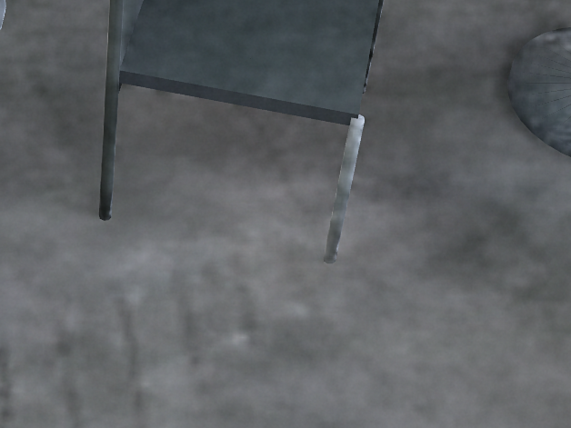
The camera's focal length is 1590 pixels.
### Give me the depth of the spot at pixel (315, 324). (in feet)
10.0

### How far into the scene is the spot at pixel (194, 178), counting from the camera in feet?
10.8

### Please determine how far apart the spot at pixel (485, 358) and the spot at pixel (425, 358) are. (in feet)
0.4

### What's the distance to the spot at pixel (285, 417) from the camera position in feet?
9.5

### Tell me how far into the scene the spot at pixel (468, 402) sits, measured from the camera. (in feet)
9.7

